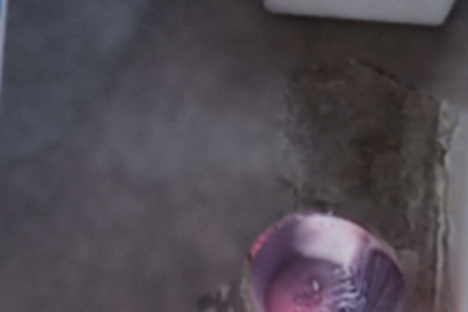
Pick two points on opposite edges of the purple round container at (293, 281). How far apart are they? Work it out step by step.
Actual size ≈ 18.1 cm
Edge pixels: (242, 287), (404, 287)
Size in the image = 404 - 242 = 162 px
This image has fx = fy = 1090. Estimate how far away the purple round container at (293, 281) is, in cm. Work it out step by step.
Depth = focal length × actual size / size in the image = 1090 × 18.1 / 162 = 121.8 cm
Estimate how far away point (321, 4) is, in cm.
138.3
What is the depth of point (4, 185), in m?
1.332
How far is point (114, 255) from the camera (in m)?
1.305
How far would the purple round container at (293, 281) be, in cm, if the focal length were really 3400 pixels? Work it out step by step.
Depth = focal length × actual size / size in the image = 3400 × 18.1 / 162 = 379.9 cm
